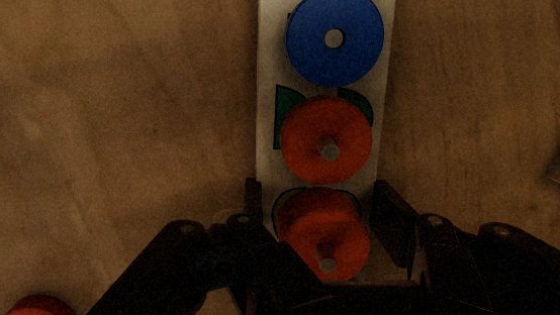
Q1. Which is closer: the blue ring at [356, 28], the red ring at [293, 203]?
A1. the blue ring

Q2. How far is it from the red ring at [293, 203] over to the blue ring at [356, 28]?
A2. around 2.9 inches

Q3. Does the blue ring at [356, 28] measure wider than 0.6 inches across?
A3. yes

